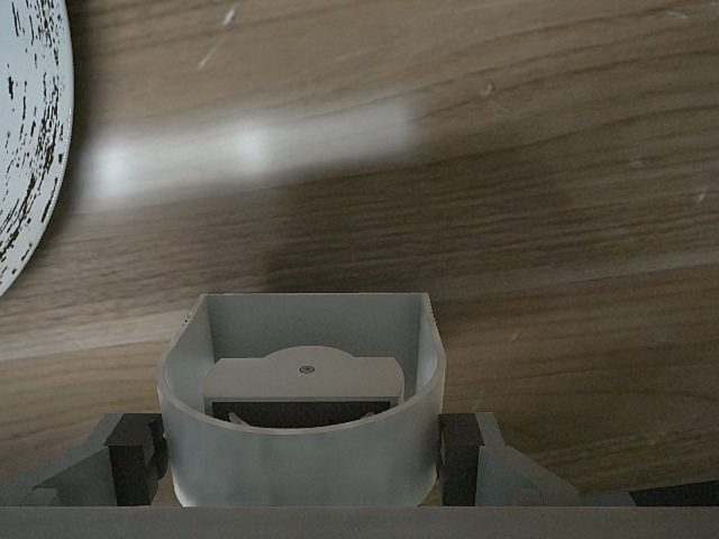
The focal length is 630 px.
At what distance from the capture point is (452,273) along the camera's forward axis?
0.817ft

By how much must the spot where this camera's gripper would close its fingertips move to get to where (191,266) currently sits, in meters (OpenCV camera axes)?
(-0.050, -0.045, 0.076)

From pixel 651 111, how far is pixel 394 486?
0.166m

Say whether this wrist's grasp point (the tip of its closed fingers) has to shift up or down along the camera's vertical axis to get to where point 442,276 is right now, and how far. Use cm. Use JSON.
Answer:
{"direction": "up", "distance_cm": 4.1}

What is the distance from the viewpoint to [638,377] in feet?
0.877

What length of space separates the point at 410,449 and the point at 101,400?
166mm

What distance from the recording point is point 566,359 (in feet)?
0.865

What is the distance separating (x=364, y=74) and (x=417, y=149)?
0.109 feet

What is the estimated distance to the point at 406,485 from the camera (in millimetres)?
157

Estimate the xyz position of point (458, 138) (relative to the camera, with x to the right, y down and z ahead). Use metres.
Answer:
(0.037, -0.048, 0.230)

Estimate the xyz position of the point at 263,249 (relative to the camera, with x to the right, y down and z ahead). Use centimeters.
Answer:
(-3.7, -0.8, 24.4)

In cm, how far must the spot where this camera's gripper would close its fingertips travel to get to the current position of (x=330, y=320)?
5.7

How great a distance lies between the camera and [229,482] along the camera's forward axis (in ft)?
0.479

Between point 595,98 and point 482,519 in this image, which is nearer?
point 482,519

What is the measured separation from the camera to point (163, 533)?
0.358 feet

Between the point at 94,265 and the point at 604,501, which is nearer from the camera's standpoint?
the point at 94,265

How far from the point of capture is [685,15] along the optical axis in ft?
0.712

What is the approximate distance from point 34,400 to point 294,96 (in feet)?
0.557

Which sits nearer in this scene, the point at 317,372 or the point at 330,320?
the point at 317,372

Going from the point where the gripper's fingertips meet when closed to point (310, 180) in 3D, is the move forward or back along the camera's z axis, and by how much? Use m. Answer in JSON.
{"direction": "forward", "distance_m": 0.065}

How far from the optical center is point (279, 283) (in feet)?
0.817

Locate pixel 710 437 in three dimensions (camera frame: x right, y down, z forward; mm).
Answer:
(156, 75, 278)

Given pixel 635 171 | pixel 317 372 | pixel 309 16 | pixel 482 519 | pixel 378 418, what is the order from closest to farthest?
pixel 482 519
pixel 378 418
pixel 317 372
pixel 309 16
pixel 635 171

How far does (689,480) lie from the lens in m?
0.286

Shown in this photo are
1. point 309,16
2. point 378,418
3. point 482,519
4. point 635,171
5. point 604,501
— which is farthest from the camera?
point 604,501

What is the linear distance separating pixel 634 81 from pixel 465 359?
0.408 feet

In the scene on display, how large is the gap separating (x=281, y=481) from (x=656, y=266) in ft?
0.591
